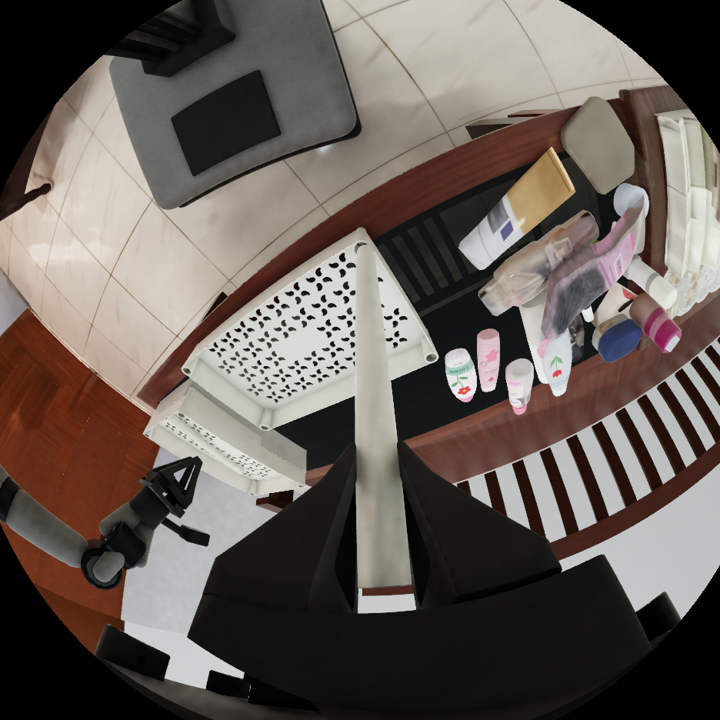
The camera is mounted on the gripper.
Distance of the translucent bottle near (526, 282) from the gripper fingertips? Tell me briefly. My estimate: 11.6 inches.
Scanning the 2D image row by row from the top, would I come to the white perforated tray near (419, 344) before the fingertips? Yes.
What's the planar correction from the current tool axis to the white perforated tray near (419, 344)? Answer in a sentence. You'd move 2.8 inches right and 2.0 inches down.
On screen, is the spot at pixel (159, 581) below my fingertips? Yes.
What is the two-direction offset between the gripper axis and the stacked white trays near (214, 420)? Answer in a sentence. Move 10.5 inches left and 7.0 inches down.
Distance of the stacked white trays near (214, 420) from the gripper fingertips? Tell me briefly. My estimate: 16.4 inches.
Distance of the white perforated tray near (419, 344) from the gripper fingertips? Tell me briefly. My estimate: 11.5 inches.
